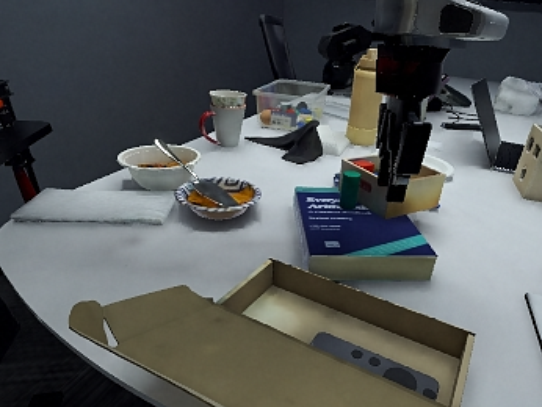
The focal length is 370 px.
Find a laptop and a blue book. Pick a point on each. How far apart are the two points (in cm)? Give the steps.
Laptop: at (509, 158), depth ≈ 108.6 cm
Blue book: at (336, 254), depth ≈ 50.1 cm
Gap in the image plane ≈ 61.9 cm
Depth gap = 108.6 - 50.1 = 58.5 cm
Distance = √(gap in the image plane² + depth gap²) = √(61.9² + 58.5²) = 85.2 cm
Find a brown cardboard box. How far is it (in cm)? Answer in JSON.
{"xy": [285, 401], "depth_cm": 26.5}
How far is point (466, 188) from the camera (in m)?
0.879
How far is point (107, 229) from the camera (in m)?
0.586
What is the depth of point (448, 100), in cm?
181.1
